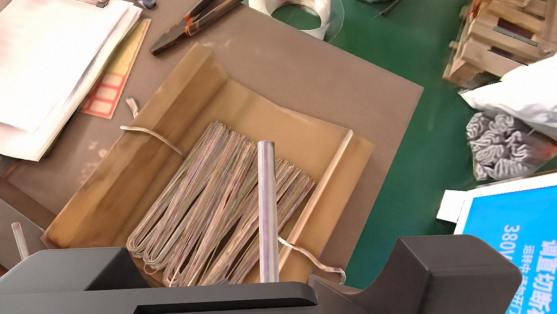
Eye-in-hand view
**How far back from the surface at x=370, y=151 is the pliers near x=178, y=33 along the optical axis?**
4.7 inches

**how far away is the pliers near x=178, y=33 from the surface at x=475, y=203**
42.9 inches

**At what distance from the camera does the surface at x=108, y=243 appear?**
11.2 inches

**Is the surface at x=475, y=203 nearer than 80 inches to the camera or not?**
yes

